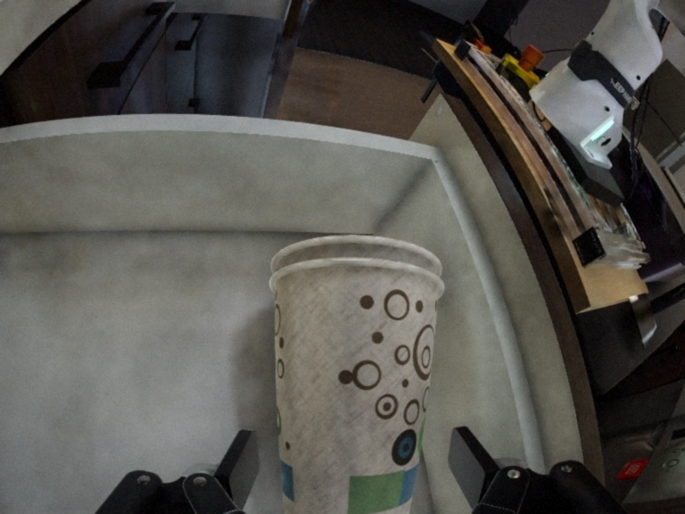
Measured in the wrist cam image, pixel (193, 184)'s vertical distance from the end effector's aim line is 12.4 centimeters up.
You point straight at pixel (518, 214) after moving 8.2 centimeters right and 10.6 centimeters up.
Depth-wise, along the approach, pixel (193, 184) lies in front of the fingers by 1.9 centimeters.
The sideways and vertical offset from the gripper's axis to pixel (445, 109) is 5.9 centimeters right and 17.8 centimeters up.
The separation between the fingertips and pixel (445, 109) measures 19.1 centimeters.
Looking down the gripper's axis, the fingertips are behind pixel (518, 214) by 0.5 centimeters.
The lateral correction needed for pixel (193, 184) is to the left.
